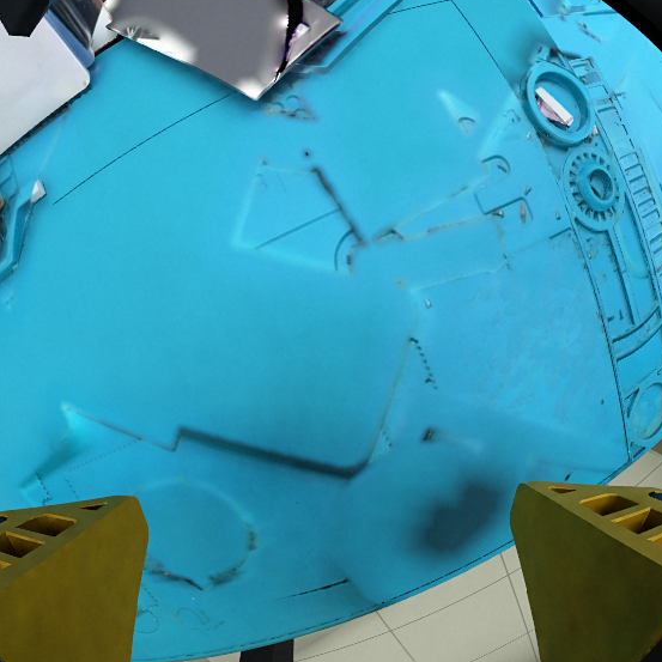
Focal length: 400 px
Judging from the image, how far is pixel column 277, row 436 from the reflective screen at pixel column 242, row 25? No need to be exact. Roughly 17 centimeters
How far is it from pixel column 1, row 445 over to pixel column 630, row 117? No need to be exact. Roughly 37 centimeters
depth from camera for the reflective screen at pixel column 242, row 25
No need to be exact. Roughly 12 centimeters
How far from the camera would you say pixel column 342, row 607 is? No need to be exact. Roughly 17 centimeters
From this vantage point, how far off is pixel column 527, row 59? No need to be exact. Roughly 14 centimeters
